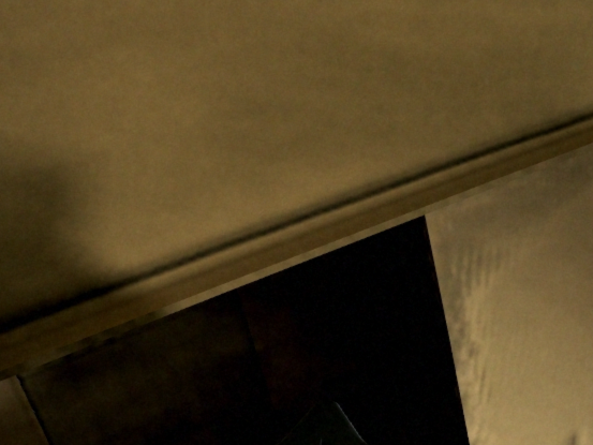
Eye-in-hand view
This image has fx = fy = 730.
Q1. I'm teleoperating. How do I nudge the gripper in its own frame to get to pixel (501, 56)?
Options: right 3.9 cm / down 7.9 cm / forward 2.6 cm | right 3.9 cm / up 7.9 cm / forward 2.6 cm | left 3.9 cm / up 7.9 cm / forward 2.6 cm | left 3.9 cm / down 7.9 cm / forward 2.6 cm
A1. right 3.9 cm / up 7.9 cm / forward 2.6 cm

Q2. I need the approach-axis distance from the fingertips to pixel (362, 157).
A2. 1.7 cm

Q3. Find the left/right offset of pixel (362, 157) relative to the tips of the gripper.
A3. Right 0.8 cm

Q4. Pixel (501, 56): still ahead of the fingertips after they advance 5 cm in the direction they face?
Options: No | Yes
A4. No

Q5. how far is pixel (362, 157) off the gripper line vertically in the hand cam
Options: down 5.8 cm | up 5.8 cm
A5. up 5.8 cm

